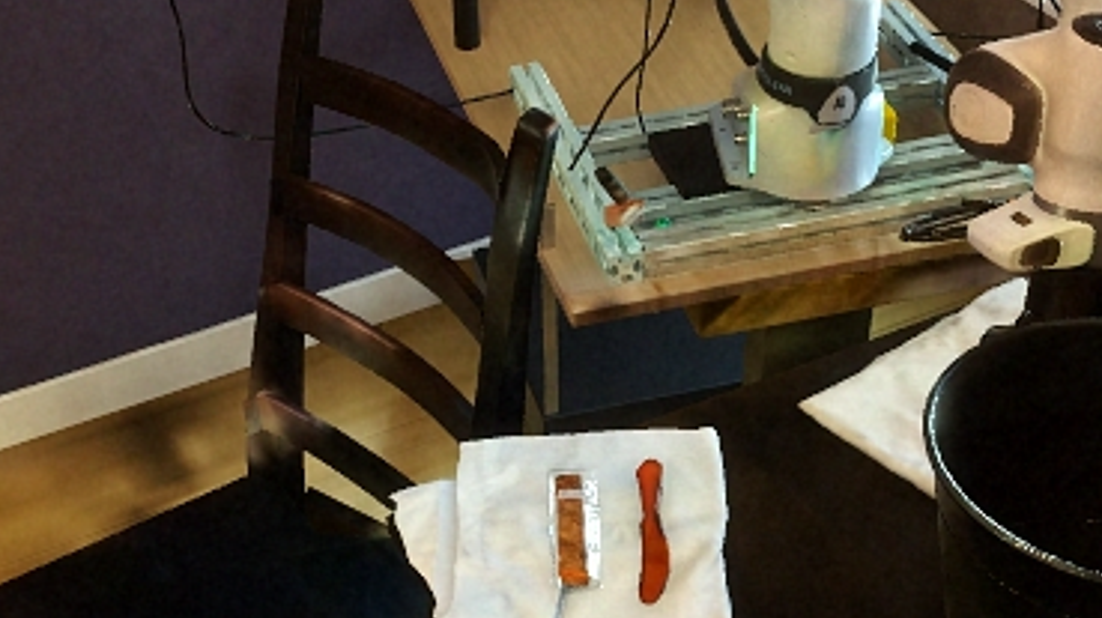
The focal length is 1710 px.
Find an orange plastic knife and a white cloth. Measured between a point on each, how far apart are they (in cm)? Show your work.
Orange plastic knife: at (652, 520), depth ~ 149.1 cm
White cloth: at (485, 604), depth ~ 144.6 cm
Difference across the image ~ 16.4 cm
Depth difference = 149.1 - 144.6 = 4.5 cm
Total distance = sqrt(difference across the image**2 + depth difference**2) = sqrt(16.4**2 + 4.5**2) = 17.0 cm
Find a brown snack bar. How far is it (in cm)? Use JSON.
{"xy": [568, 523], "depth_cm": 147.9}
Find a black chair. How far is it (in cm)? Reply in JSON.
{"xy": [234, 616], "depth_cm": 190.6}
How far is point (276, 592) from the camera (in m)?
1.928
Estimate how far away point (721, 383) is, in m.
2.530
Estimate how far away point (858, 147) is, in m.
1.791
